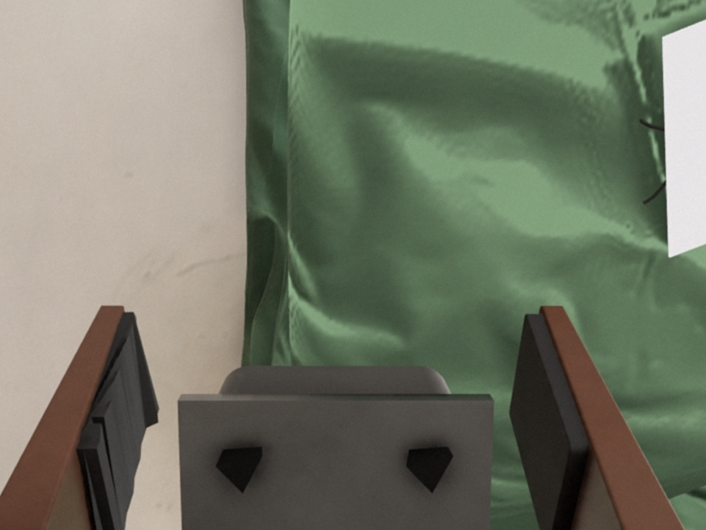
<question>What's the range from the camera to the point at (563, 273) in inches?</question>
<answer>7</answer>
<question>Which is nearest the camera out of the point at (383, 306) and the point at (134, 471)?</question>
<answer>point at (134, 471)</answer>
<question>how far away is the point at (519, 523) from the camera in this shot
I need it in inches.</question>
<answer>8</answer>
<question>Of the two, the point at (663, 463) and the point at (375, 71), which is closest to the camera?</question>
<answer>point at (375, 71)</answer>
